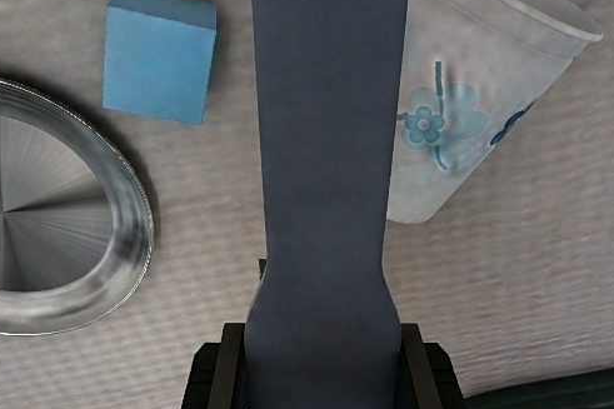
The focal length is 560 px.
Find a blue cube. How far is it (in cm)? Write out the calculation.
Position in the image: (156, 46)
Endpoints: (105, 44), (211, 61)
Size in pixels = √((211 - 105)² + (61 - 44)²) = 107 px
Actual size ≈ 3.5 cm
Depth = focal length × actual size / size in pixels = 560 × 3.5 / 107 = 18.3 cm
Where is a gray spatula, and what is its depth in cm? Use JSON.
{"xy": [327, 125], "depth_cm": 10.0}
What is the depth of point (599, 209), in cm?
30.3
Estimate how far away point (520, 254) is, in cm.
31.6
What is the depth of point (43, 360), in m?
0.323
